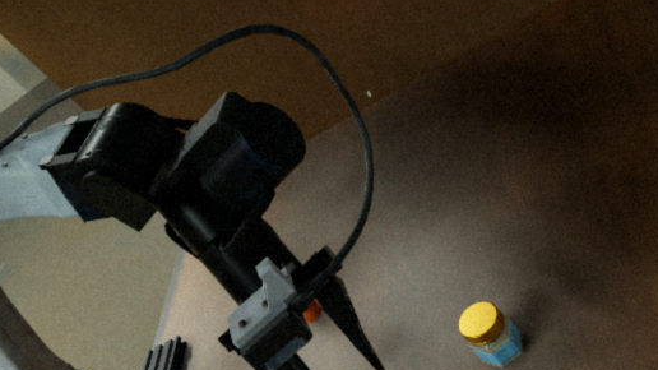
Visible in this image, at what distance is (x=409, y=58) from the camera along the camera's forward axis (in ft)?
3.824

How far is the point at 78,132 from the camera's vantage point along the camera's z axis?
0.576m

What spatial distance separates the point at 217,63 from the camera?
1.178m

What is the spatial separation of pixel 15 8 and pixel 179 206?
2.356 feet

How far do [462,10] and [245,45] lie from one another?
32.1 centimetres

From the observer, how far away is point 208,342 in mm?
1040

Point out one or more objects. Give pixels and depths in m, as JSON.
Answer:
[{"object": "small container", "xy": [506, 347], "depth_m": 0.709}]

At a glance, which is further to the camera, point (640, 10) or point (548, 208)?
point (640, 10)

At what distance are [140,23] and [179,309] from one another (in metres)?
0.432

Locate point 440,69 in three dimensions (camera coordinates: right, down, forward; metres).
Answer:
(0.166, -0.172, 1.164)

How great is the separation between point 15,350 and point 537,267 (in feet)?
1.716

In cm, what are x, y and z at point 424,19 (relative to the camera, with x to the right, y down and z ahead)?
(13.7, -23.9, 112.5)

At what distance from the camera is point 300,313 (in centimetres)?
49.3

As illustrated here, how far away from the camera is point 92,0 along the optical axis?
1.111 m

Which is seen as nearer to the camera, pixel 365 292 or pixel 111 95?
pixel 365 292

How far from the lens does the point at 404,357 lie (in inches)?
31.67

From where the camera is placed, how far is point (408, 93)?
1.172 meters

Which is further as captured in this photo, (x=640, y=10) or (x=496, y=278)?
(x=640, y=10)
